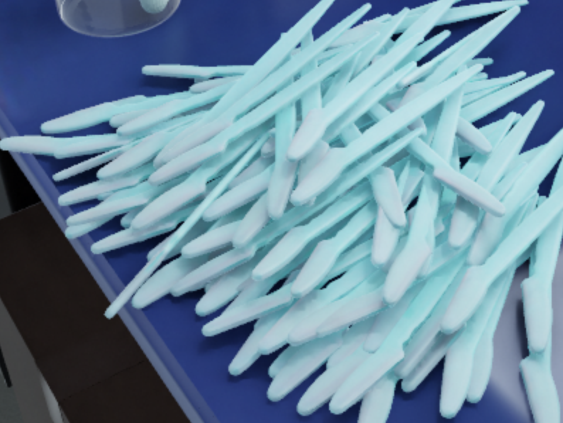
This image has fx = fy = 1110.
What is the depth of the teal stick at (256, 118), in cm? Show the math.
Actual size ≈ 13.3 cm
Edge pixels: (152, 185), (358, 53)
Size in pixels = √((358 - 152)² + (185 - 53)²) = 245 px
Depth = focal length · actual size / size in pixels = 1110 · 13.3 / 245 = 60.3 cm
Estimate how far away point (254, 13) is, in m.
0.732
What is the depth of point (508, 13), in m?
0.669
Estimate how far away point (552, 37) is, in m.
0.684
